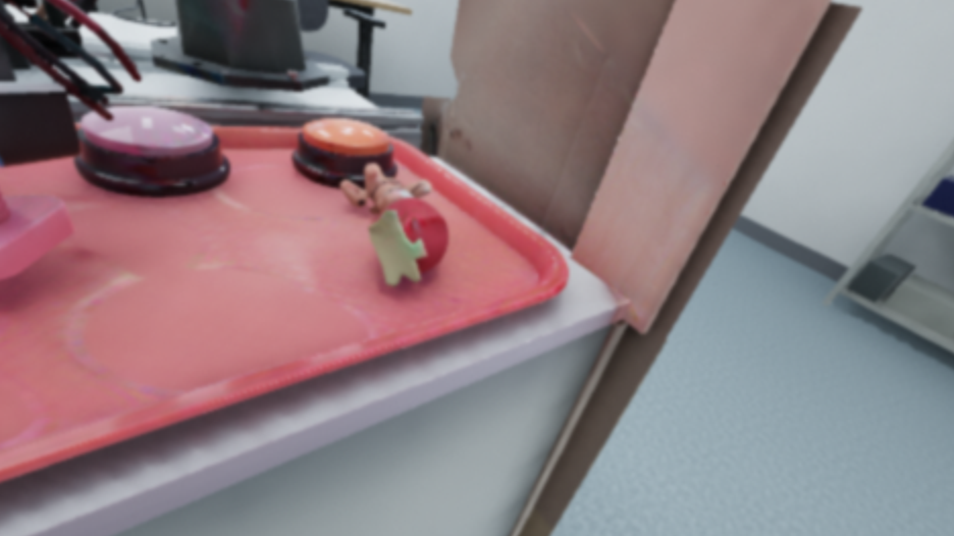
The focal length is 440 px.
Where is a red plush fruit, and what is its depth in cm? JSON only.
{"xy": [420, 239], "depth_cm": 24.7}
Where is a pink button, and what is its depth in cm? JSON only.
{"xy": [170, 164], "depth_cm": 28.1}
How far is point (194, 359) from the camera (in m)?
0.190
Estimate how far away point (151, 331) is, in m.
0.197
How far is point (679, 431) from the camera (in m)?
1.276
